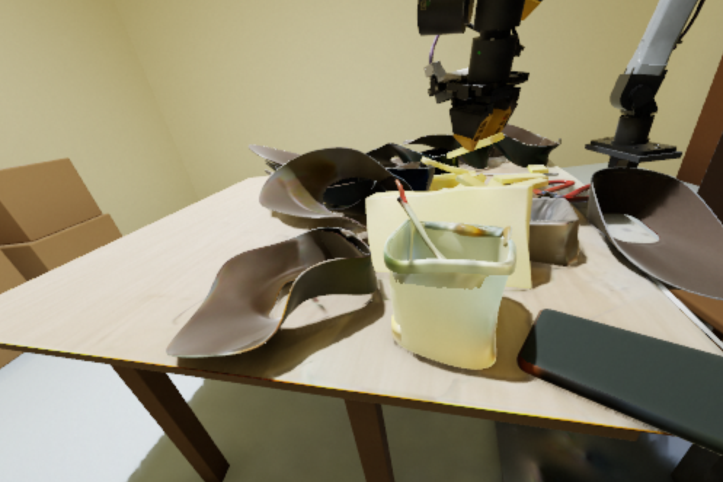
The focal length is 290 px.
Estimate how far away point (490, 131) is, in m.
0.470
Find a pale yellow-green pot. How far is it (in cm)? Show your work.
Position in the image: (456, 322)
Edges: (389, 290), (501, 298)
Apparent size = √((501 - 389)² + (298 - 290)²) = 112 px
Real size ≈ 8.1 cm
Distance = focal length · real size / apparent size = 290 · 8.1 / 112 = 21.0 cm
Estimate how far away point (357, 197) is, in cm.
52.0
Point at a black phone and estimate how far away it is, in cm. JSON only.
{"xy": [646, 370], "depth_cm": 19.1}
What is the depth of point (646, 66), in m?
0.607
